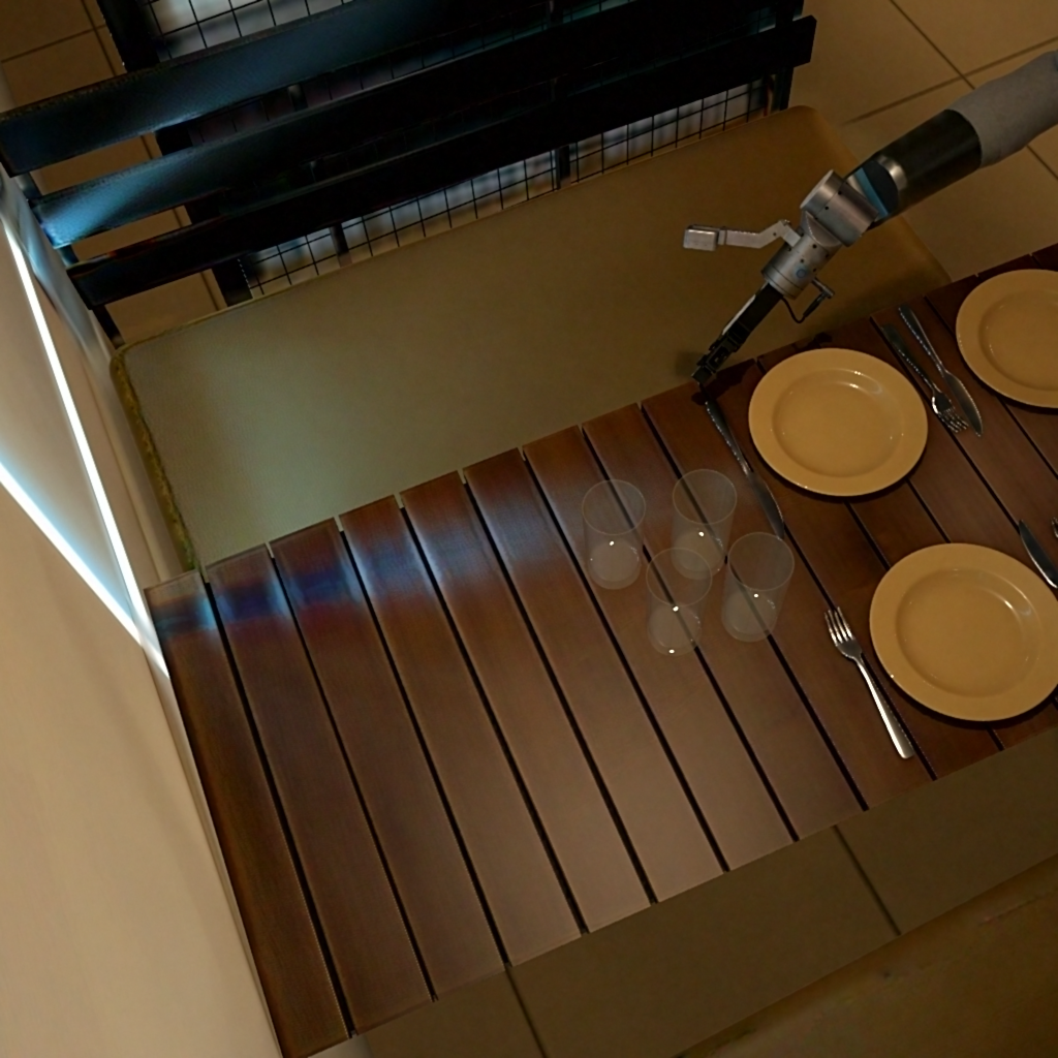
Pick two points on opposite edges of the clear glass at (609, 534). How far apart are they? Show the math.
True size ≈ 6.9 cm
Endpoints: (584, 534), (643, 534)
Apparent size = 643 - 584 = 59 px
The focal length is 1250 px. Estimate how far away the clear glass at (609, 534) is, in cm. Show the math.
Distance = focal length · true size / apparent size = 1250 · 6.9 / 59 = 146.2 cm
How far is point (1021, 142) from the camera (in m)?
1.55
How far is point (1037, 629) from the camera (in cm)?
146.7
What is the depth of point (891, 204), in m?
1.54
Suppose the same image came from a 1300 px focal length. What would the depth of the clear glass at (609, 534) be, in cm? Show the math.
Distance = focal length · true size / apparent size = 1300 · 6.9 / 59 = 152.0 cm
